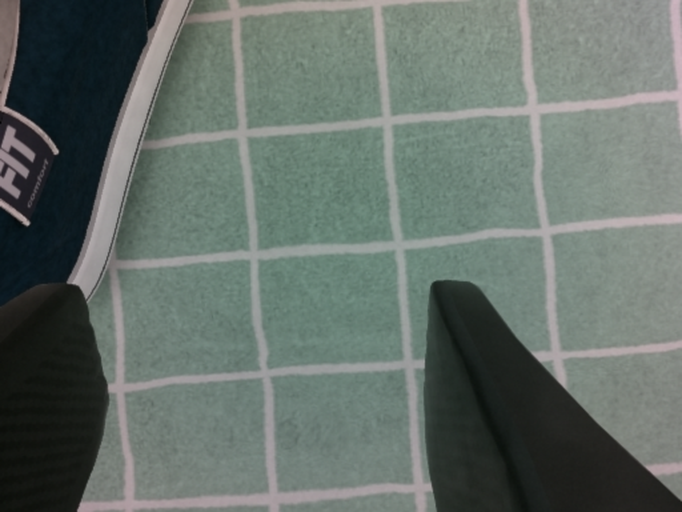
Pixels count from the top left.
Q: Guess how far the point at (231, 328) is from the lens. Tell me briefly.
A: 22.3 centimeters or so.
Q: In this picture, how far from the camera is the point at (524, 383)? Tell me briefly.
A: Looks like 6.4 centimeters.
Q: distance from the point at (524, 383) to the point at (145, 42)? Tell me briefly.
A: My estimate is 17.0 centimeters.
